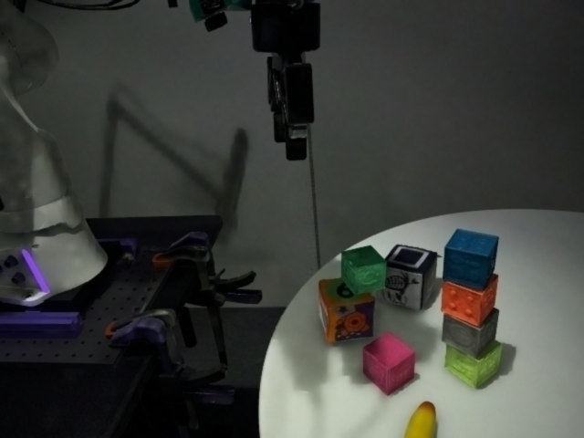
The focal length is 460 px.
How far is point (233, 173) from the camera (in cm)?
171.0
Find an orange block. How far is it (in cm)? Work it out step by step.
Pixel: (338, 314)
Edges: (345, 283), (350, 339)
Size in pixels = sqrt((350 - 345)^2 + (339 - 283)^2) = 56 px
True size: about 8.9 cm
Distance = focal length * true size / size in pixels = 460 * 8.9 / 56 = 73.1 cm
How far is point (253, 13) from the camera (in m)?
0.484
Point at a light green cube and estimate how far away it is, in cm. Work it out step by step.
Pixel: (483, 371)
Edges: (446, 367), (499, 362)
Size in pixels = sqrt((499 - 446)^2 + (367 - 362)^2) = 53 px
True size: about 7.3 cm
Distance = focal length * true size / size in pixels = 460 * 7.3 / 53 = 63.4 cm
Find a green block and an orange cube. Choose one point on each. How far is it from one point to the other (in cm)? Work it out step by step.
Green block: pixel (365, 265), depth: about 71.5 cm
Orange cube: pixel (464, 297), depth: about 60.7 cm
Gap across the image: about 11.7 cm
Depth gap = 71.5 - 60.7 = 10.8 cm
Straight-line distance = sqrt(gap across the image^2 + depth gap^2) = sqrt(11.7^2 + 10.8^2) = 15.9 cm
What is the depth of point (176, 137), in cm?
166.5
